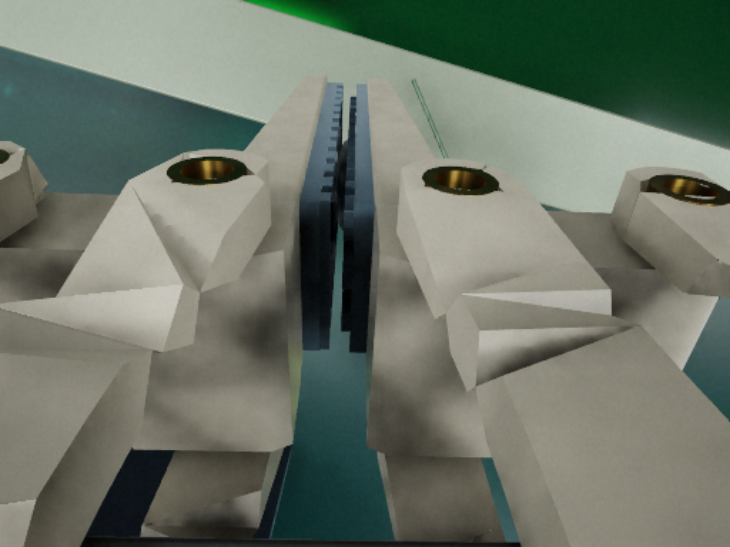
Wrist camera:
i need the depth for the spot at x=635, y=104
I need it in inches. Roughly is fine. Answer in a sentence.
It's roughly 10 in from the lens.
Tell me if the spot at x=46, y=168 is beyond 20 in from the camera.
No.
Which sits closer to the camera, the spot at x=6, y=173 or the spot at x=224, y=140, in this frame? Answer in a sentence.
The spot at x=6, y=173 sits closer.
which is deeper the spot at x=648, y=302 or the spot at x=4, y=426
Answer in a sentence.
That would be the spot at x=648, y=302.
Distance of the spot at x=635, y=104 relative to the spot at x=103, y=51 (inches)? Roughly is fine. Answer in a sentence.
That's roughly 9 in.
